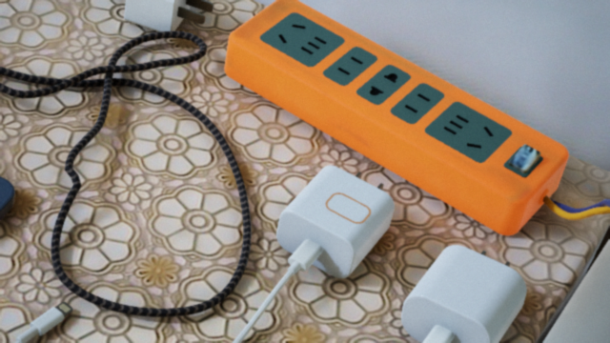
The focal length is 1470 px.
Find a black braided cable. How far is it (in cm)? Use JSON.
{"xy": [114, 69], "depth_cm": 77.7}
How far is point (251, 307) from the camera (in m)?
0.687
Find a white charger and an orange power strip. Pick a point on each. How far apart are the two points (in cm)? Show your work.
White charger: at (324, 233), depth ≈ 69.5 cm
Orange power strip: at (502, 152), depth ≈ 75.2 cm
Offset across the image ≈ 10.0 cm
Depth offset = 75.2 - 69.5 = 5.7 cm
Distance = sqrt(offset across the image^2 + depth offset^2) = sqrt(10.0^2 + 5.7^2) = 11.5 cm
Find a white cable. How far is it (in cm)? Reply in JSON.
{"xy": [276, 287], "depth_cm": 68.0}
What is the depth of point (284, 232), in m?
0.709
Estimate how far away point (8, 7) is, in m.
0.820
